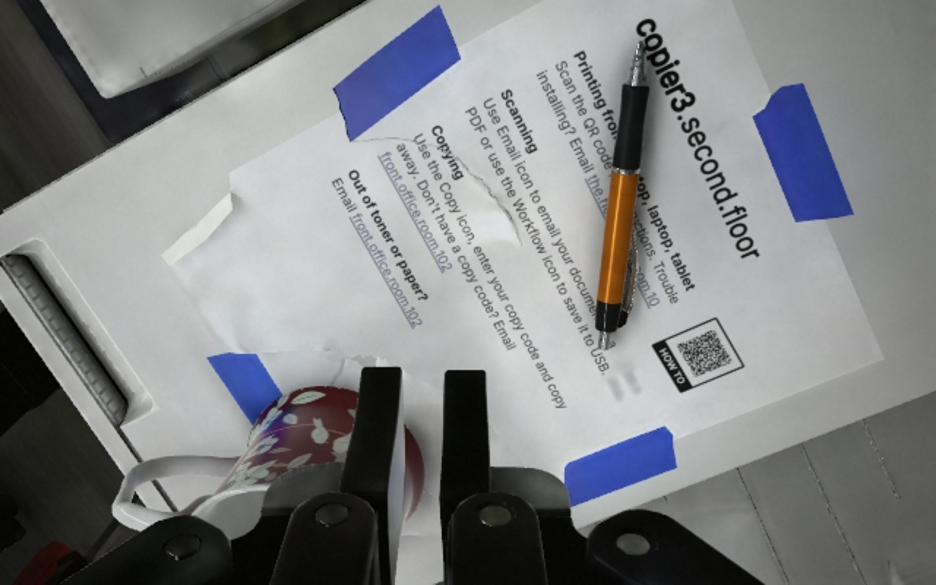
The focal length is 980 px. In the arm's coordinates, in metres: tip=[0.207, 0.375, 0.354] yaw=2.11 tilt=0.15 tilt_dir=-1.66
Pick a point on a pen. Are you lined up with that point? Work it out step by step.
Pen: pixel (632, 148)
Spot straight below the gripper: (523, 124)
Error right in the image: about 0.047 m
Error up in the image: about -0.007 m
Image right, in the arm's axes = (cos(yaw), sin(yaw)) = (cos(2.11), sin(2.11)) = (-0.513, 0.858)
Image up, in the arm's axes = (-sin(yaw), cos(yaw)) = (-0.858, -0.513)
Move = error right * image right + error up * image up = 0.047 * (-0.513, 0.858) + (-0.007) * (-0.858, -0.513) = (-0.018, 0.044) m
Goal = tip + move = (0.207, 0.375) + (-0.018, 0.044) = (0.189, 0.419) m
Distance to move = sqrt((-0.018)^2 + 0.044^2) = 0.048 m
Lined up (within 0.02 m)? 0.048 >= 0.02, so no
